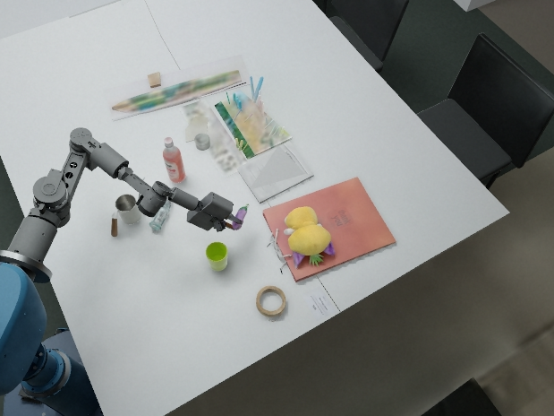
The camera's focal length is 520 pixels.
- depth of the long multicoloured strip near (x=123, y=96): 2.17 meters
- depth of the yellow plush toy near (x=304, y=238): 1.75 meters
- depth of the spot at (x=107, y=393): 1.57 meters
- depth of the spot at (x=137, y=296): 1.73 meters
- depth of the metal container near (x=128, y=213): 1.80 meters
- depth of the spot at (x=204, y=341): 1.65 meters
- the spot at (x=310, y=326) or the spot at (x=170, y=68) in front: The spot at (x=310, y=326)
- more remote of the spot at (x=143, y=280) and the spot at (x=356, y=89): The spot at (x=356, y=89)
